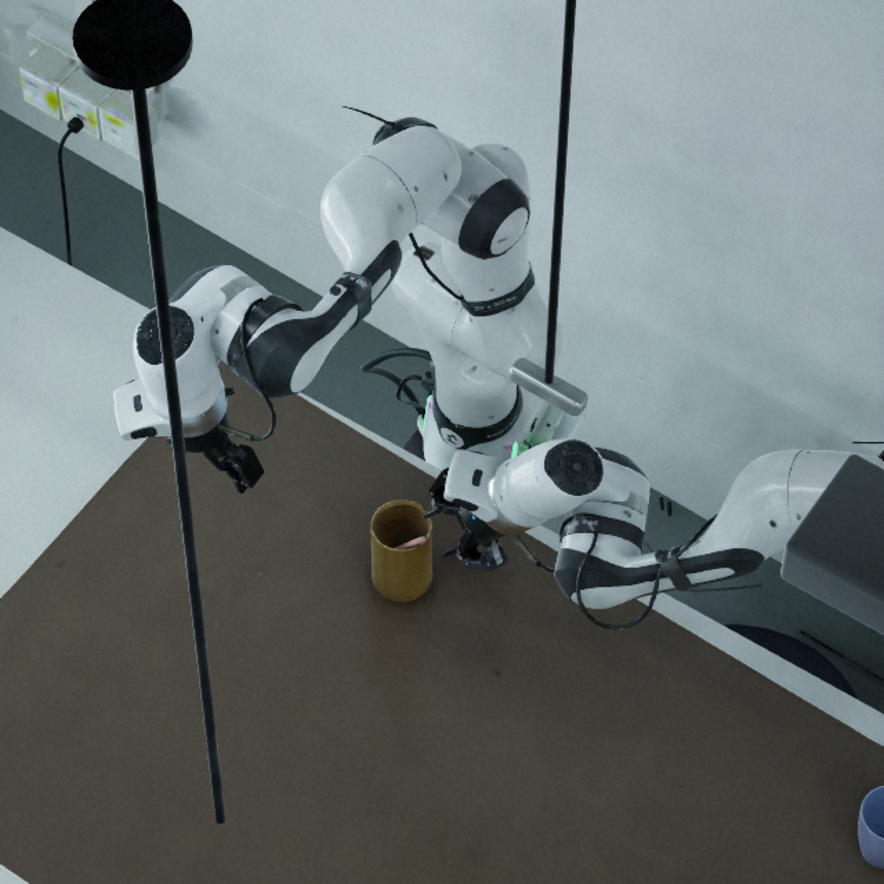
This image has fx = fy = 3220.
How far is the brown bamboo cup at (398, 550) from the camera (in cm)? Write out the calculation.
Real size ≈ 7.9 cm
Opposite edges: (371, 550), (432, 550)
Apparent size = 432 − 371 = 61 px
Depth = focal length × real size / apparent size = 3220 × 7.9 / 61 = 417.0 cm
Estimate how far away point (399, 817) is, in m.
4.116
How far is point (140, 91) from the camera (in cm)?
219.2
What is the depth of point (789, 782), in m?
4.147
